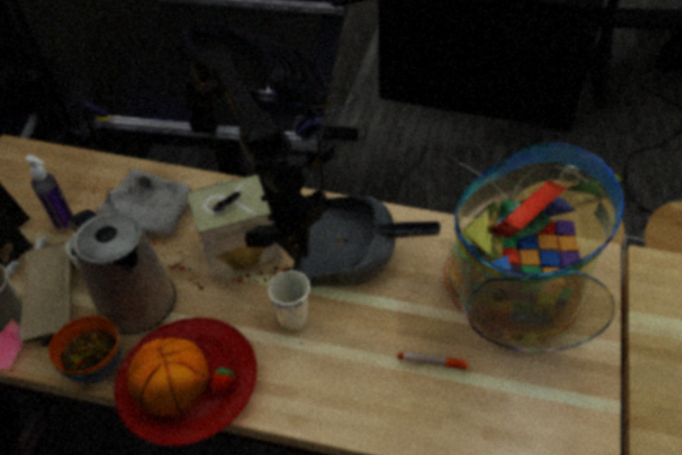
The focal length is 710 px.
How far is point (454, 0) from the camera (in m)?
2.855
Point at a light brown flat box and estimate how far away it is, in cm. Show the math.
Position in the image: (44, 286)
Opposite edges: (23, 290), (70, 294)
Apparent size = sqrt((70 - 23)**2 + (294 - 290)**2) = 47 px
True size ~ 9.3 cm
Depth = focal length * true size / apparent size = 710 * 9.3 / 47 = 140.5 cm
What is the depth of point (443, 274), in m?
1.537
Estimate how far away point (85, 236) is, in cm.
129.0
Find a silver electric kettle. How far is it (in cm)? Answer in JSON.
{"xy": [107, 274], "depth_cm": 128.0}
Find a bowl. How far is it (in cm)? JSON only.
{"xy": [78, 341], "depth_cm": 135.3}
